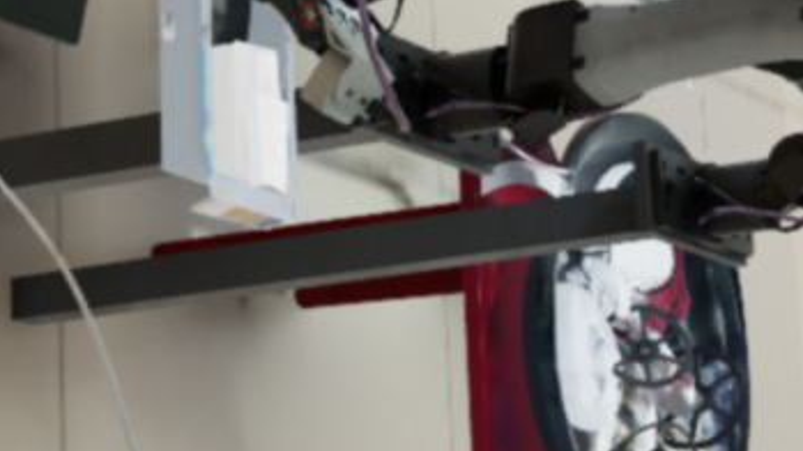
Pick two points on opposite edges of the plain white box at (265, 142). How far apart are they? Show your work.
True size ≈ 7.0 cm
Edge pixels: (265, 92), (265, 186)
Size in pixels = 186 − 92 = 94 px
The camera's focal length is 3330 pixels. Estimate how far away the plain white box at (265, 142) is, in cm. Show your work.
Depth = focal length × true size ÷ size in pixels = 3330 × 7.0 ÷ 94 = 248.0 cm
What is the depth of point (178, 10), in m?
2.365
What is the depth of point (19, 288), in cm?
328.8
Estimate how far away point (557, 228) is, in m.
2.987
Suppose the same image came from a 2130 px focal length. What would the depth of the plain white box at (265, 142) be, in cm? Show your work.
Depth = focal length × true size ÷ size in pixels = 2130 × 7.0 ÷ 94 = 158.6 cm
